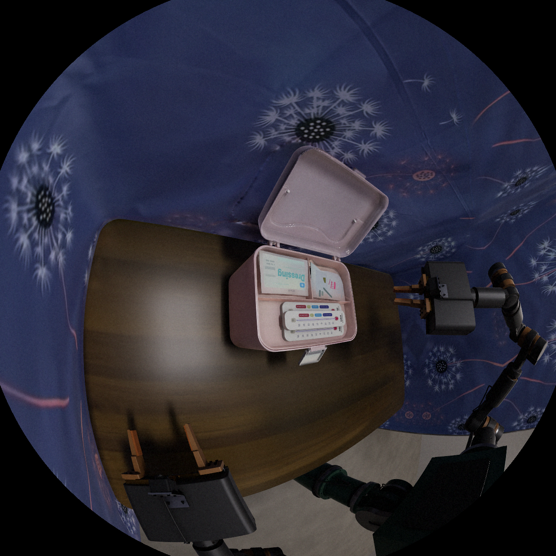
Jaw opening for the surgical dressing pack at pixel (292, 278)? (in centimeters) Approx. 6.4 cm
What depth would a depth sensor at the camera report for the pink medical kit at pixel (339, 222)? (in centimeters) Approx. 38.2 cm
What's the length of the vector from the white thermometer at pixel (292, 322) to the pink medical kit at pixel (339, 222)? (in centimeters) Approx. 21.4 cm
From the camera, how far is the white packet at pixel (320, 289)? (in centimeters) Approx. 37.6 cm
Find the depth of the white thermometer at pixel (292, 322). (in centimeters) Approx. 31.3 cm
